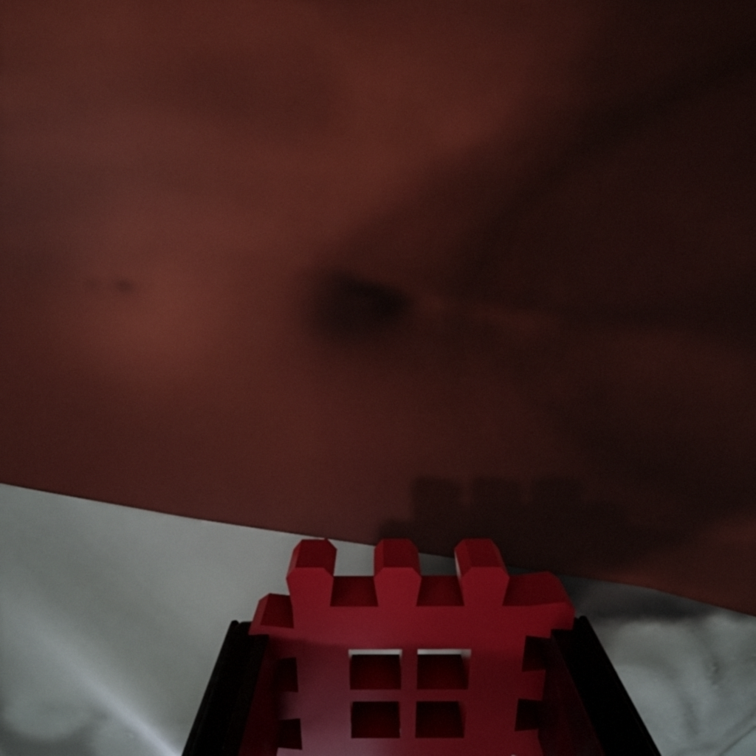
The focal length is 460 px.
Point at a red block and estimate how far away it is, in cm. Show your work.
Position in the image: (435, 717)
Endpoints: (270, 647), (537, 647)
Apparent size = 537 - 270 = 267 px
Real size ≈ 4.2 cm
Distance = focal length * real size / apparent size = 460 * 4.2 / 267 = 7.2 cm
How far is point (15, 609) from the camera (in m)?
0.11
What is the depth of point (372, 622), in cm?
6.8
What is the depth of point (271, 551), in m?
0.10
